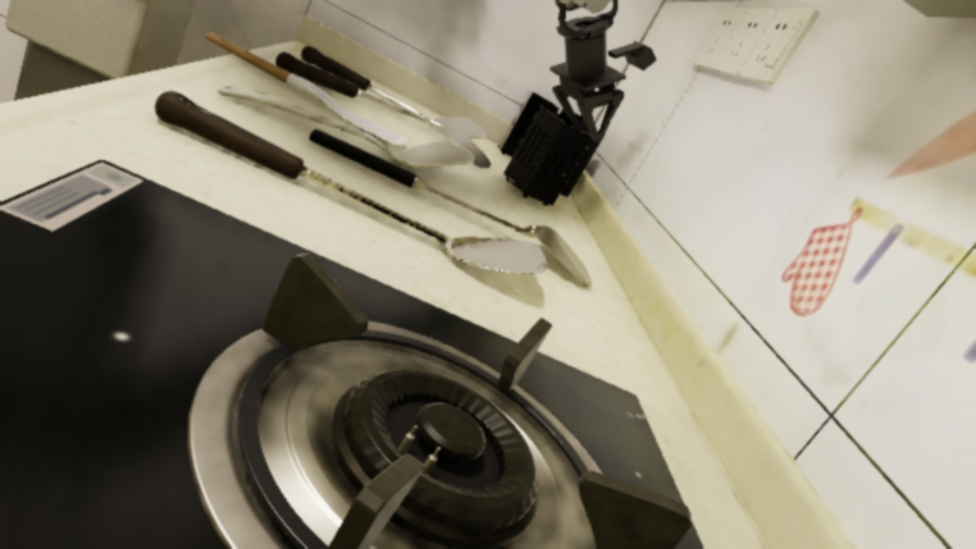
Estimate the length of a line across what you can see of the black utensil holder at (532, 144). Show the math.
Physical size ~ 9.7 cm
Edges: (520, 143), (571, 172)
Size in the image = sqrt((571 - 520)**2 + (172 - 143)**2) = 59 px
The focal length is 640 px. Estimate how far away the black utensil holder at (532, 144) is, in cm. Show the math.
Distance = focal length * physical size / size in the image = 640 * 9.7 / 59 = 105.2 cm
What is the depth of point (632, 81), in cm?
121.6
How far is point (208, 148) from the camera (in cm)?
55.9
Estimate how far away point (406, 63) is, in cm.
126.5
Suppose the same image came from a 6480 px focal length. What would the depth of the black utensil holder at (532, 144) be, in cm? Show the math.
Distance = focal length * physical size / size in the image = 6480 * 9.7 / 59 = 1065.4 cm
